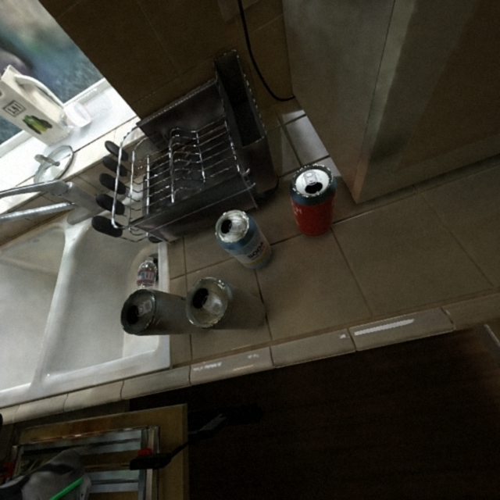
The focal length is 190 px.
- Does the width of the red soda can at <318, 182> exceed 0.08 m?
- nope
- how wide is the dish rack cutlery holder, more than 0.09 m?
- nope
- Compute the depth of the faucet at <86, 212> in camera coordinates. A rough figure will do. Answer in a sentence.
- That's 0.63 m.
